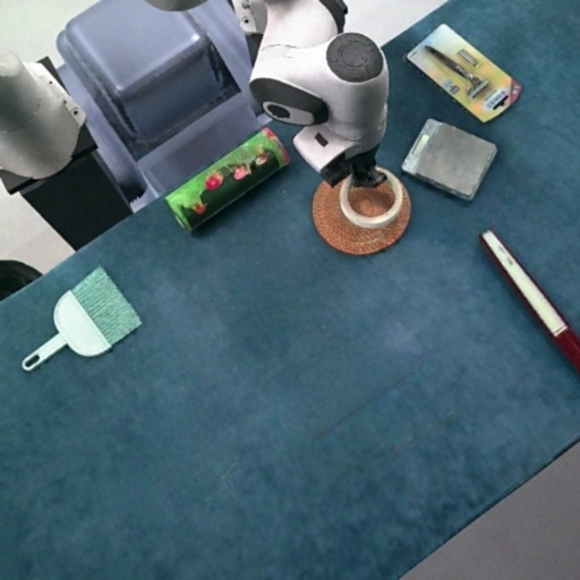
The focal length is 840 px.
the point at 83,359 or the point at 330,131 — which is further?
the point at 83,359

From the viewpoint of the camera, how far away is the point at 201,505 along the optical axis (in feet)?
4.157

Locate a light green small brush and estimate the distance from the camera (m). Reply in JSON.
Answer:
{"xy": [90, 326], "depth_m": 1.355}

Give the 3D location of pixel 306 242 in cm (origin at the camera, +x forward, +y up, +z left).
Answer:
(137.3, 7.7, -2.7)

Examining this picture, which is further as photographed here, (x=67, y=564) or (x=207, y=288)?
(x=207, y=288)

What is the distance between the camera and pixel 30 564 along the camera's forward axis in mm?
1262

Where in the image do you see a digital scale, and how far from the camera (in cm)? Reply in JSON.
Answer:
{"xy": [462, 151], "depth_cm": 137.7}

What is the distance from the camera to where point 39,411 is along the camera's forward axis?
1.329m

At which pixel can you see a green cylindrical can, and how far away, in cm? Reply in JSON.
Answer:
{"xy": [201, 197], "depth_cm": 134.2}

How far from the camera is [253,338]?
4.378 ft

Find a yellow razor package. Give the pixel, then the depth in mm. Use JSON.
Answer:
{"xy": [455, 60], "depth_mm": 1423}

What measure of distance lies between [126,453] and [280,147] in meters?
0.540

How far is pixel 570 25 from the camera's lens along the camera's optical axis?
1.451 metres

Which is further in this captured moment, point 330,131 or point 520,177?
point 520,177

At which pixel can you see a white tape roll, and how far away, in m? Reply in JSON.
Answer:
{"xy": [360, 222], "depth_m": 1.321}

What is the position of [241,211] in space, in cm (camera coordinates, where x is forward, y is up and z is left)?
(139.9, 13.1, 8.0)

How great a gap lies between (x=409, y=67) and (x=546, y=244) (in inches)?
15.25

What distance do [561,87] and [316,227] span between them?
0.479 metres

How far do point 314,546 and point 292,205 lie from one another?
0.541 meters

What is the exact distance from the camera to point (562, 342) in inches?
50.25

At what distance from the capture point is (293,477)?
1268 mm

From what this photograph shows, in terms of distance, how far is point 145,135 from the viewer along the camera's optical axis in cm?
158.3
